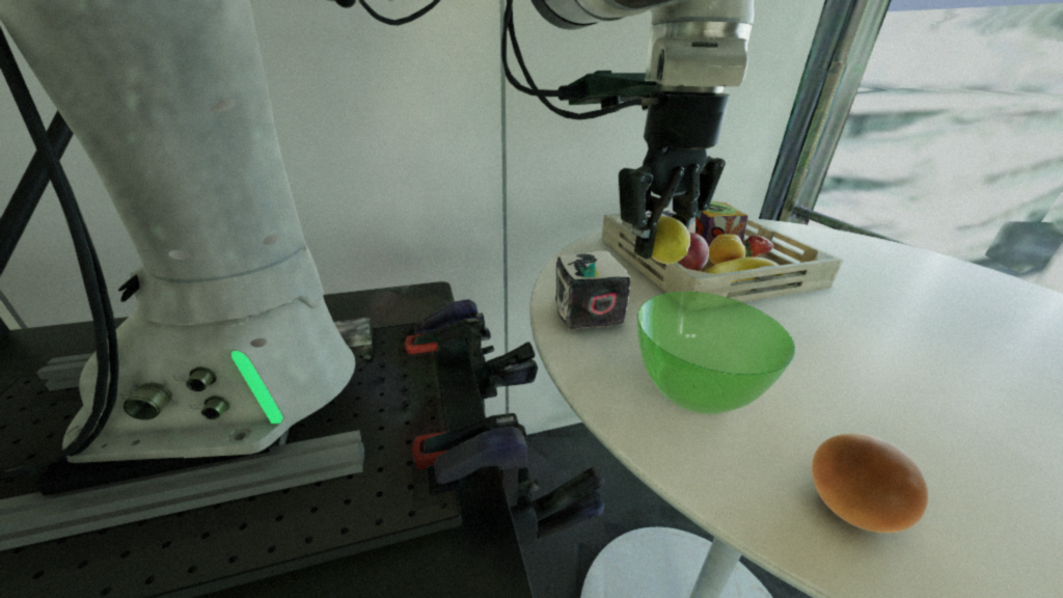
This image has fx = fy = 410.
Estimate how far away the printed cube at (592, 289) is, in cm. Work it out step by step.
True size ~ 10.7 cm
Edges: (592, 252), (592, 327)
Size in pixels = 327 - 252 = 75 px
Depth = focal length * true size / size in pixels = 410 * 10.7 / 75 = 58.5 cm
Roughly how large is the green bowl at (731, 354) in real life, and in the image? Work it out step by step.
True size ~ 14.5 cm
Edges: (640, 352), (794, 352)
Size in pixels = 794 - 640 = 154 px
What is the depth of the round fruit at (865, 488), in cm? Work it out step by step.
True size ~ 6.9 cm
Edges: (849, 523), (889, 442)
Size in pixels = sqrt((889 - 849)**2 + (523 - 442)**2) = 90 px
Depth = focal length * true size / size in pixels = 410 * 6.9 / 90 = 31.4 cm
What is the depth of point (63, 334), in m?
0.563
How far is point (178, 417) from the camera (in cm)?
34.0
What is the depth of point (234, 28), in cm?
22.8
